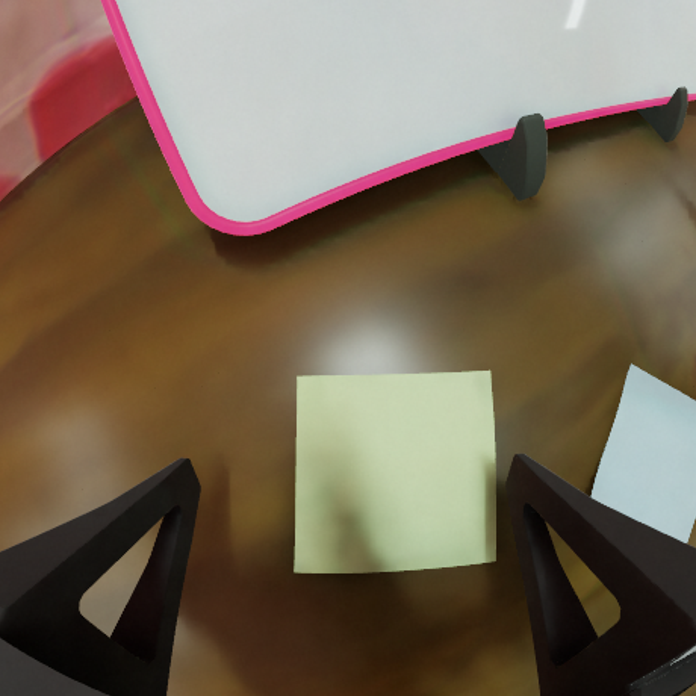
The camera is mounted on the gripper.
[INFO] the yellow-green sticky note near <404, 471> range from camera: 135 mm.
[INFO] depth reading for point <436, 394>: 141 mm.
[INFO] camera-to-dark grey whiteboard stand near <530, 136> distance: 127 mm.
